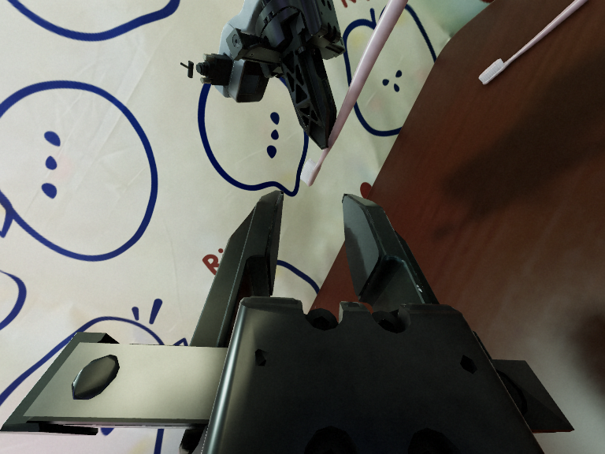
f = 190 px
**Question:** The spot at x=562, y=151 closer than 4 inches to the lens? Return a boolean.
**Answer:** False

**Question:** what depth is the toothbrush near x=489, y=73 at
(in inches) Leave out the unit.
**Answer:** 11.3

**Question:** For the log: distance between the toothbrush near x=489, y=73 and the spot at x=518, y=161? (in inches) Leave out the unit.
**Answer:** 7.0

